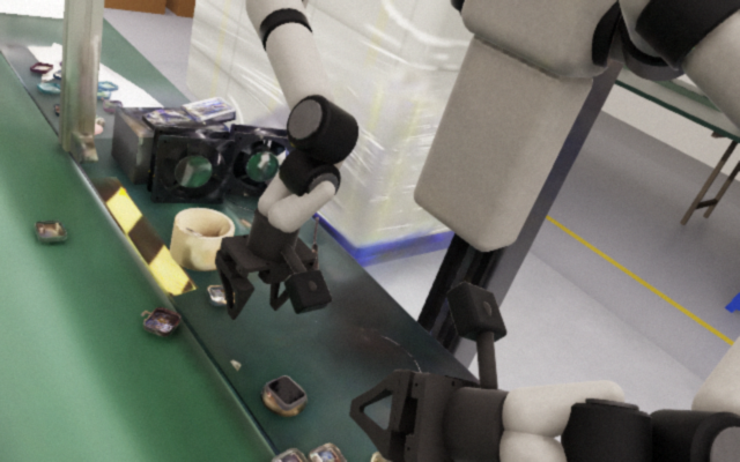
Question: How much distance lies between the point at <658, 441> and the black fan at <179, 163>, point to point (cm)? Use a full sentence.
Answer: The 3D distance between the point at <658, 441> and the black fan at <179, 163> comes to 81.4 cm.

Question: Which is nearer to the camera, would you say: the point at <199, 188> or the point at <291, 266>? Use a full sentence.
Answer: When the point at <199, 188> and the point at <291, 266> are compared by distance to the camera, the closer is the point at <291, 266>.

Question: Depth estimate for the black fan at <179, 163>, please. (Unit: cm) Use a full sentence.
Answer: The distance between the camera and the black fan at <179, 163> comes out to 98.5 cm.

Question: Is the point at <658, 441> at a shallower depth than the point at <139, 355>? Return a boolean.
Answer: true

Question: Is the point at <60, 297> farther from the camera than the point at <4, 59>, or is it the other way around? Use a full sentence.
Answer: Depth comparison of the point at <60, 297> and the point at <4, 59>: the farther is the point at <4, 59>.

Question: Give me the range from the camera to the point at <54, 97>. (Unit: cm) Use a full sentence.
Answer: Relative to the camera, the point at <54, 97> sits at a depth of 122.8 cm.

